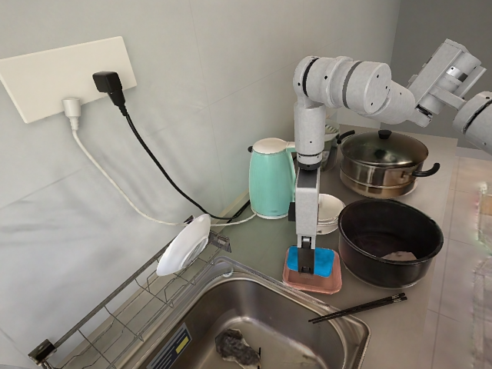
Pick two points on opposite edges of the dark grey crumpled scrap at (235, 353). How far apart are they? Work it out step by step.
Actual span ≈ 7.0 cm
Edge pixels: (227, 360), (247, 344)
Span in the image = √((247 − 227)² + (360 − 344)²) = 26 px
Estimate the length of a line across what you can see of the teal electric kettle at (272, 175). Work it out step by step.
Actual span ≈ 25.3 cm
Edge pixels: (272, 137), (272, 216)
Span in the image = 216 − 137 = 79 px
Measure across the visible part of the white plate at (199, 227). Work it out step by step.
Actual span ≈ 16.9 cm
Edge pixels: (157, 275), (210, 222)
Span in the image = √((210 − 157)² + (275 − 222)²) = 75 px
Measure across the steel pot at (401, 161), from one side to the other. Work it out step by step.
Actual span ≈ 23.2 cm
Edge pixels: (388, 130), (388, 198)
Span in the image = 198 − 130 = 68 px
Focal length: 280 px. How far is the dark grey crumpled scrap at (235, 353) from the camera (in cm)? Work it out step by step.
Depth = focal length × actual span ÷ span in the image = 280 × 7.0 ÷ 26 = 75.4 cm
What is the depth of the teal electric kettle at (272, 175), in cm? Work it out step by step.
Depth = focal length × actual span ÷ span in the image = 280 × 25.3 ÷ 79 = 89.7 cm
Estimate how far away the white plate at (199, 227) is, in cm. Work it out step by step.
Depth = focal length × actual span ÷ span in the image = 280 × 16.9 ÷ 75 = 63.1 cm
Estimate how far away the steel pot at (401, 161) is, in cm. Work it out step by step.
Depth = focal length × actual span ÷ span in the image = 280 × 23.2 ÷ 68 = 95.5 cm
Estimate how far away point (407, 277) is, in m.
0.64
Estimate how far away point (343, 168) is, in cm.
103.1
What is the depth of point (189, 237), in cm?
62.7
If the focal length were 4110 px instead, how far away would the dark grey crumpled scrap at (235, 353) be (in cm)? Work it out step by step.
Depth = focal length × actual span ÷ span in the image = 4110 × 7.0 ÷ 26 = 1106.5 cm
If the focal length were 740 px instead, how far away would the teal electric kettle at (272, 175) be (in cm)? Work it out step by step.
Depth = focal length × actual span ÷ span in the image = 740 × 25.3 ÷ 79 = 237.0 cm
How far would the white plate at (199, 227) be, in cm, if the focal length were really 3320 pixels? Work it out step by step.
Depth = focal length × actual span ÷ span in the image = 3320 × 16.9 ÷ 75 = 748.1 cm
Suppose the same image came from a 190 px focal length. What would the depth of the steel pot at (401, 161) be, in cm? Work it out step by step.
Depth = focal length × actual span ÷ span in the image = 190 × 23.2 ÷ 68 = 64.8 cm
